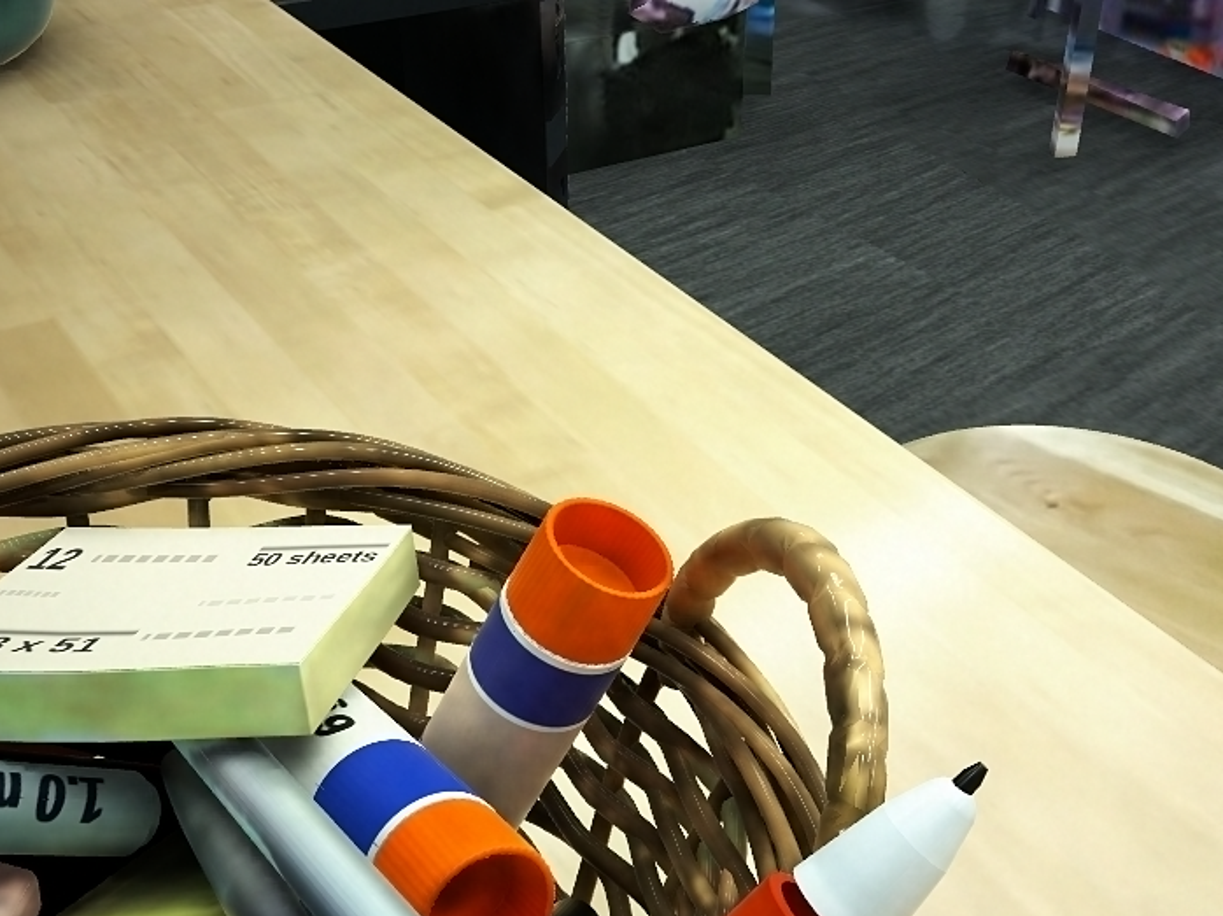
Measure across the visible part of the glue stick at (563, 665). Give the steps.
Actual size ≈ 1.7 cm
Endpoints: (485, 619), (606, 691)
Size in pixels = √((606 − 485)² + (691 − 619)²) = 141 px
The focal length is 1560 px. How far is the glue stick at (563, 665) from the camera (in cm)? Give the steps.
Distance from the camera = focal length × actual size ÷ size in pixels = 1560 × 1.7 ÷ 141 = 18.8 cm
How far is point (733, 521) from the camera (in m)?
0.418
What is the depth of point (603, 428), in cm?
45.3
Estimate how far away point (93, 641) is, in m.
0.185
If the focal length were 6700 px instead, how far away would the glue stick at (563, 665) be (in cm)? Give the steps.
Distance from the camera = focal length × actual size ÷ size in pixels = 6700 × 1.7 ÷ 141 = 80.8 cm
